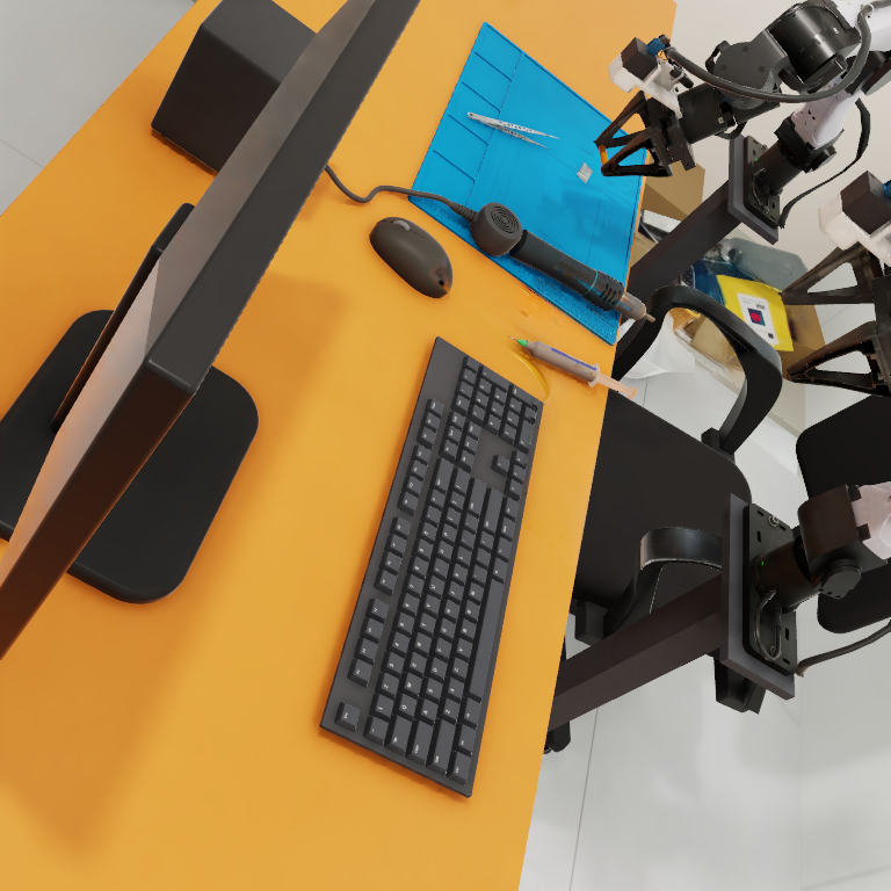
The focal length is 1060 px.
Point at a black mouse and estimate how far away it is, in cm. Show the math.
Position in the image: (412, 243)
Endpoints: (378, 221), (451, 288)
Span in pixels = sqrt((451 - 378)^2 + (288 - 221)^2) = 99 px
True span ≈ 10.2 cm
Depth = focal length * true span / span in pixels = 1060 * 10.2 / 99 = 109.2 cm
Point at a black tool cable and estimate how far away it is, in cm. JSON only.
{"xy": [426, 196], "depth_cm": 116.9}
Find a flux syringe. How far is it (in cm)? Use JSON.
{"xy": [588, 370], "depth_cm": 117.3}
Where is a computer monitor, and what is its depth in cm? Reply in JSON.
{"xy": [103, 486], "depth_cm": 44.8}
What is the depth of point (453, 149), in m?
1.272
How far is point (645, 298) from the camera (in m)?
1.869
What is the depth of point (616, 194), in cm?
143.8
